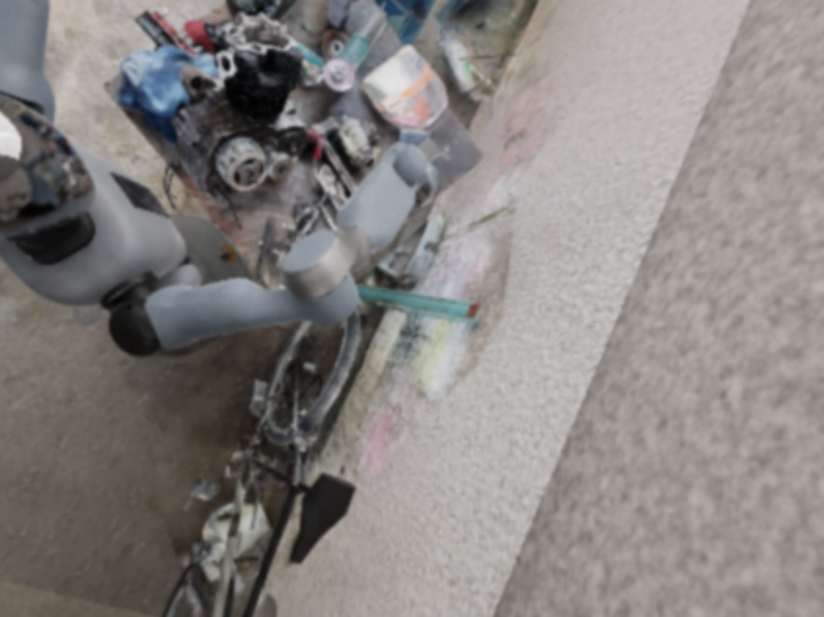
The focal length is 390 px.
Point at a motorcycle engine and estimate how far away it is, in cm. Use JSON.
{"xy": [250, 115], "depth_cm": 94.6}
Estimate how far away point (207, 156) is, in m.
0.95
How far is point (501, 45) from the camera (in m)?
2.17
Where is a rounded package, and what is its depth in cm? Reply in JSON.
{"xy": [388, 88], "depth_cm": 121.7}
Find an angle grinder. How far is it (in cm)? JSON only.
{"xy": [345, 67], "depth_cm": 113.5}
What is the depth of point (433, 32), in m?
2.07
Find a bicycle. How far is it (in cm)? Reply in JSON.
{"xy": [336, 505], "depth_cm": 107.9}
